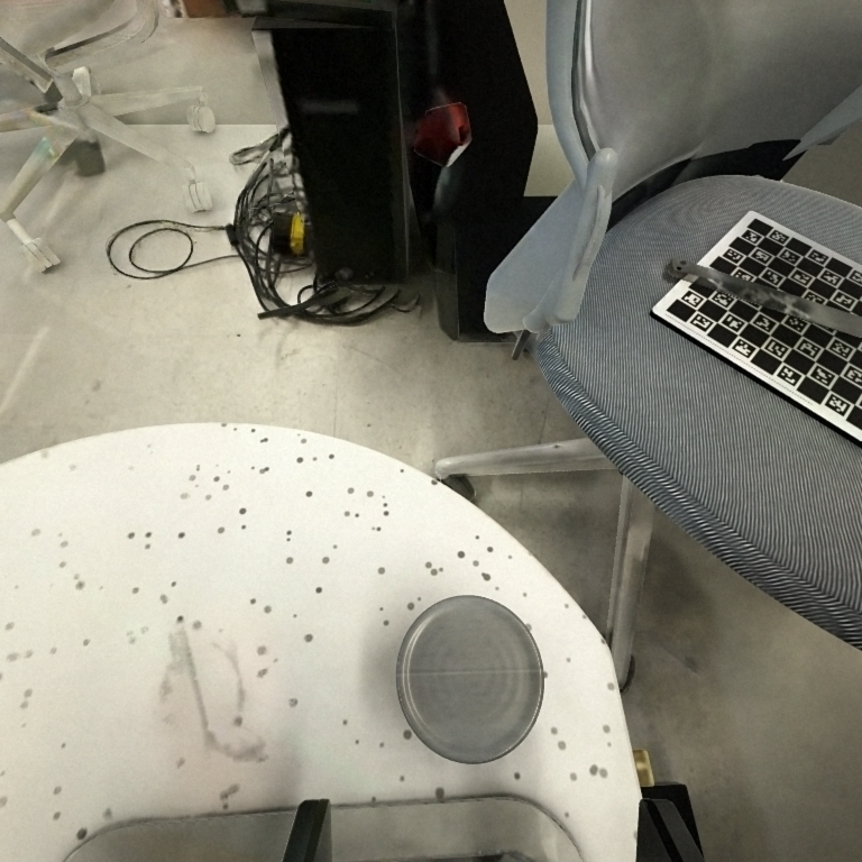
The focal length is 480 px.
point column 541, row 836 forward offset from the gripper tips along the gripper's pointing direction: 5 centimetres
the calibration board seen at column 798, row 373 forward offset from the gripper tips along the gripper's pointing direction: 30 centimetres
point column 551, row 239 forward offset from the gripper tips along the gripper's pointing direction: 25 centimetres
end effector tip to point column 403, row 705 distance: 3 centimetres
